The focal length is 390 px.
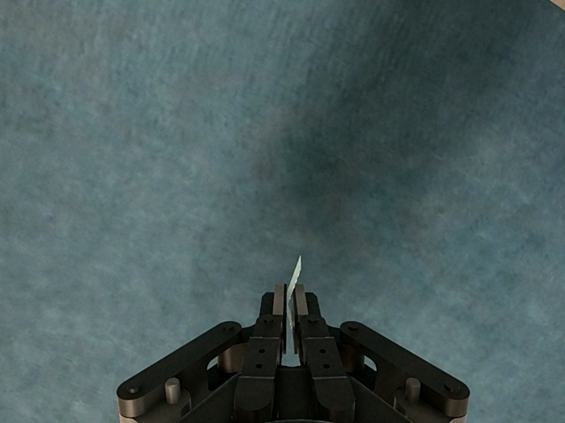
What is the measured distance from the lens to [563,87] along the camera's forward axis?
0.25 meters

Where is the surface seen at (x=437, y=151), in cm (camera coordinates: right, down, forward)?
(10.3, -4.0, 26.0)

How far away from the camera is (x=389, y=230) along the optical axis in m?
0.27

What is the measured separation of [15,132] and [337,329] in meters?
0.24

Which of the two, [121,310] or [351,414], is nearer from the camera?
[351,414]

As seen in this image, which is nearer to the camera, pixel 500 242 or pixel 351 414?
pixel 351 414

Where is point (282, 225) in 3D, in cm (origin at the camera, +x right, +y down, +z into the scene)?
(0.0, 1.0, 27.3)

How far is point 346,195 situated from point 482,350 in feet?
0.54

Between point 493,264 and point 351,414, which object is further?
point 493,264

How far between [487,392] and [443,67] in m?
0.25

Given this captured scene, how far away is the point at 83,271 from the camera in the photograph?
282mm

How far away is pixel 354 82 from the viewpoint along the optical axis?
248 mm

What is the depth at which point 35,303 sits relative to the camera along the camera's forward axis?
0.29 metres

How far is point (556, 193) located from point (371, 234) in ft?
0.42

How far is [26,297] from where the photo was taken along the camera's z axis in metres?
0.29

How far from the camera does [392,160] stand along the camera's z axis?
0.26 metres

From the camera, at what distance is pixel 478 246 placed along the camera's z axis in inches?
10.94

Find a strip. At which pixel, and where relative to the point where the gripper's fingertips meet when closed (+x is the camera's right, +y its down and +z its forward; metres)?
(290, 288), offset (0.001, -0.009, -0.002)
